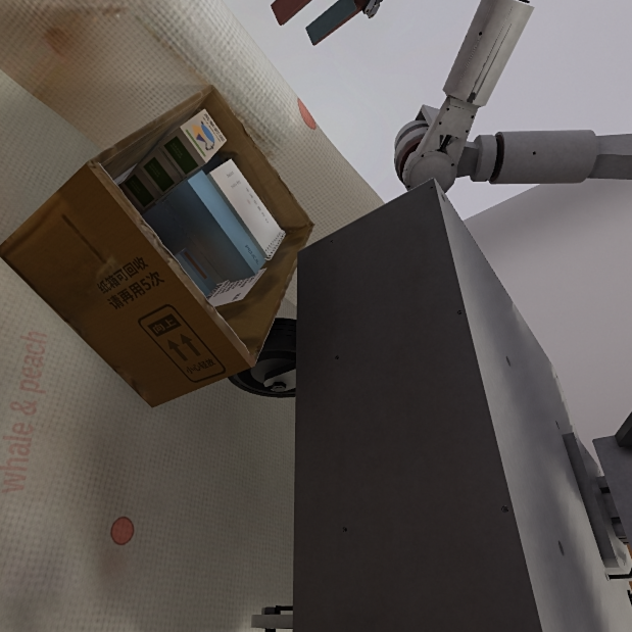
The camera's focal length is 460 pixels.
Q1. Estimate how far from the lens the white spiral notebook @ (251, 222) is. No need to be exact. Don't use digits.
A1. sixty-five centimetres

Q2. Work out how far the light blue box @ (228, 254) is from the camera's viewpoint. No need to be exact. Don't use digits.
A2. sixty-two centimetres

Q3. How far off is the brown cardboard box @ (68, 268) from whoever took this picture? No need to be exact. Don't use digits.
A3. forty-seven centimetres

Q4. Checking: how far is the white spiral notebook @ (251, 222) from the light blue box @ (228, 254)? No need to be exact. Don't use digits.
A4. seven centimetres

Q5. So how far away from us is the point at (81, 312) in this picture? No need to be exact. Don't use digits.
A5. fifty-one centimetres

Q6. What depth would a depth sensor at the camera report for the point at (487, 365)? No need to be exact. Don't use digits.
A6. forty-one centimetres

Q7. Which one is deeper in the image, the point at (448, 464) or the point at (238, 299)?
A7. the point at (238, 299)

